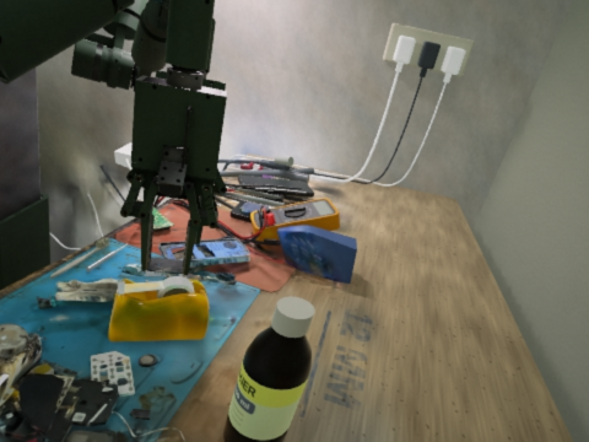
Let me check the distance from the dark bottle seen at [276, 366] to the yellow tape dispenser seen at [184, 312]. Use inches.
7.5 inches
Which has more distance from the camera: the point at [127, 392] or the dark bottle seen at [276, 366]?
the point at [127, 392]
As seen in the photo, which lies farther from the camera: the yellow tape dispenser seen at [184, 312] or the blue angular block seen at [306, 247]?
the blue angular block
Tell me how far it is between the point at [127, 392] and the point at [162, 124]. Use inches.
10.5 inches
